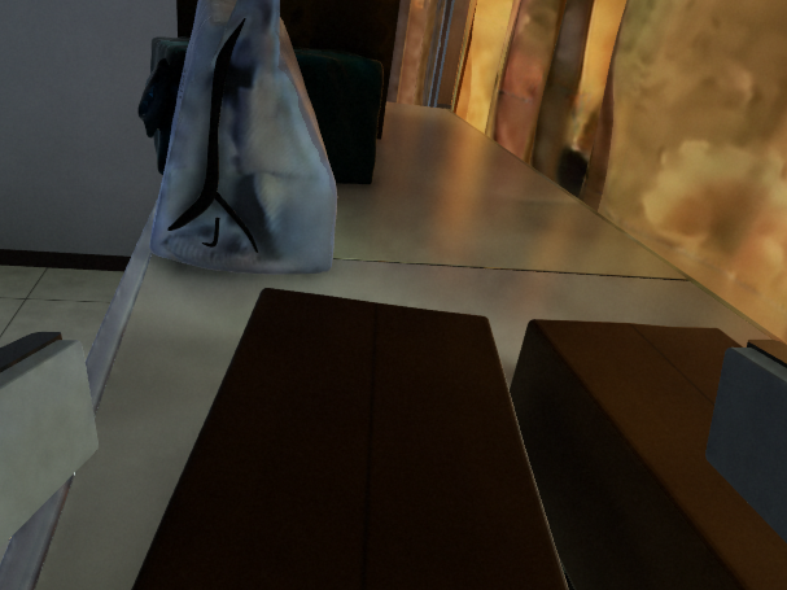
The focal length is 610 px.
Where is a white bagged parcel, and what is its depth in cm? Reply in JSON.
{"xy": [228, 177], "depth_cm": 32.5}
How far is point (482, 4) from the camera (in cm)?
90.4
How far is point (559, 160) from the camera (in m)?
0.757
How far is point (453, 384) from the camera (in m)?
0.183
